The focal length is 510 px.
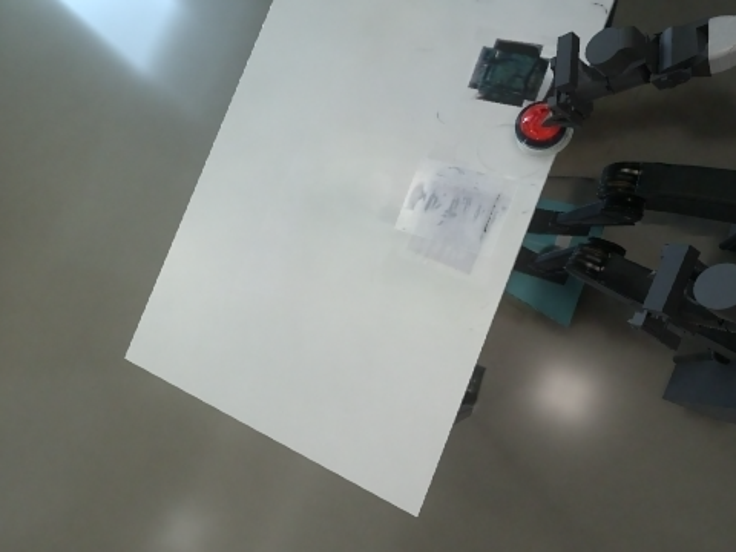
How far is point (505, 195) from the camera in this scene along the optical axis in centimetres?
113.4

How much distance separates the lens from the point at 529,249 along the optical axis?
1.79 metres

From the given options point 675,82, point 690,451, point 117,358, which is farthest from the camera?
point 117,358

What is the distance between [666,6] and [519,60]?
41.83 inches

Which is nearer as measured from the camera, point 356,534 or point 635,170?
point 635,170

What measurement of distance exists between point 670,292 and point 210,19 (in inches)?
96.33

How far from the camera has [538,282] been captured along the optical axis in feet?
5.78

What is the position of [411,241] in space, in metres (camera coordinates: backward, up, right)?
(-1.171, 0.078, 0.095)

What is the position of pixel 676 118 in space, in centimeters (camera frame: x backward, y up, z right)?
(-178.1, 52.0, 101.4)

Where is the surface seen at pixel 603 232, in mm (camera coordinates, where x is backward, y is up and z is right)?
(-1776, 145, 777)

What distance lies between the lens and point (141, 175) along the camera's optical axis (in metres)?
2.37

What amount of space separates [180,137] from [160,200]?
12.28 inches

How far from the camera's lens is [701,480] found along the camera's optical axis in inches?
62.12

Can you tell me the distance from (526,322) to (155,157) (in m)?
1.80

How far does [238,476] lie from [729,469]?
1607mm

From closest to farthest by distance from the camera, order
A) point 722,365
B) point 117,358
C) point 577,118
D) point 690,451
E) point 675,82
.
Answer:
point 675,82 → point 577,118 → point 722,365 → point 690,451 → point 117,358

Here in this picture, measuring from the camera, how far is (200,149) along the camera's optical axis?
2.30 meters

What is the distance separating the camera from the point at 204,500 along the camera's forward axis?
6.497ft

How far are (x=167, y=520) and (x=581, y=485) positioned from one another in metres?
1.54

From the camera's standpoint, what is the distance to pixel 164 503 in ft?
6.64

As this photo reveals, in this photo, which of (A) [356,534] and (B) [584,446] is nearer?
(B) [584,446]

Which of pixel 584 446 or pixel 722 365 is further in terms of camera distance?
pixel 584 446

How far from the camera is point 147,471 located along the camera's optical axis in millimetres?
2071
